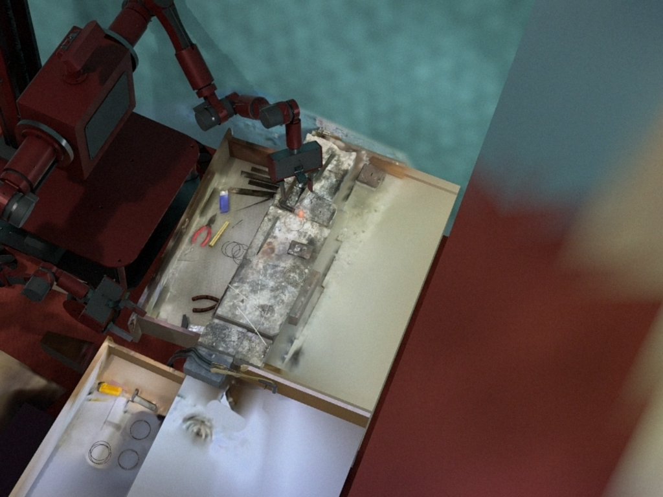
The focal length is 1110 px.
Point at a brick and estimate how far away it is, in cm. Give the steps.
Pixel: (294, 317)
Edge pixels: (290, 324), (317, 271)
Span in pixels = sqrt((317 - 290)**2 + (324 - 271)**2) = 59 px
Real span ~ 18.1 cm
Depth = focal length * real span / span in pixels = 1110 * 18.1 / 59 = 340.5 cm
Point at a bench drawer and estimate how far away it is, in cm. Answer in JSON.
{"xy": [169, 301], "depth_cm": 350.8}
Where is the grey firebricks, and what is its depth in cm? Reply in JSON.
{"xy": [325, 185], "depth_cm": 351.9}
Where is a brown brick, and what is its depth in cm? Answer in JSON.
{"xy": [372, 177], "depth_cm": 361.0}
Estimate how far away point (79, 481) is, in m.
3.163
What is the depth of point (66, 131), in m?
3.029
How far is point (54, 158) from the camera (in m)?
3.066
